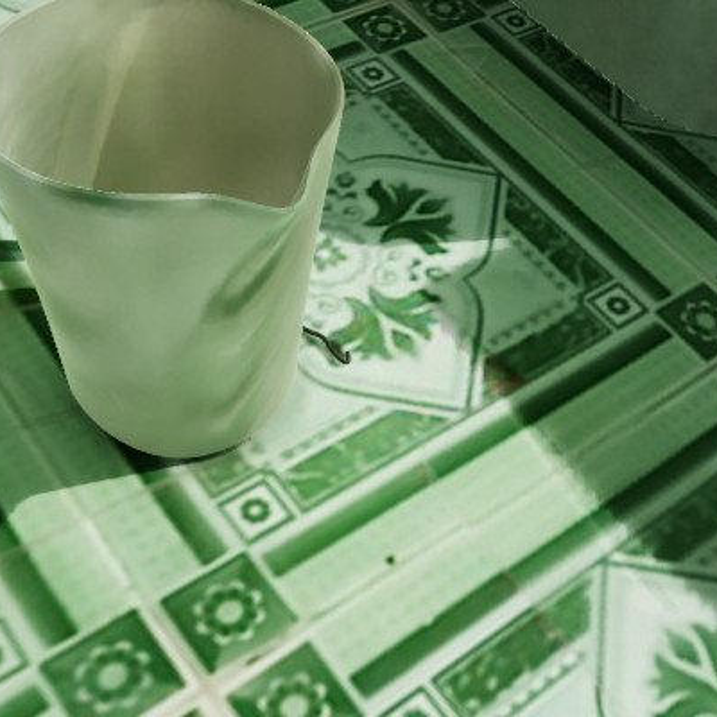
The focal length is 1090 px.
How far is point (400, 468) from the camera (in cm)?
45.1
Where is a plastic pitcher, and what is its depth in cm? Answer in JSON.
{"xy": [199, 178], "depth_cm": 44.6}
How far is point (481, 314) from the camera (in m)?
0.51
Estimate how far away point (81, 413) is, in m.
0.45
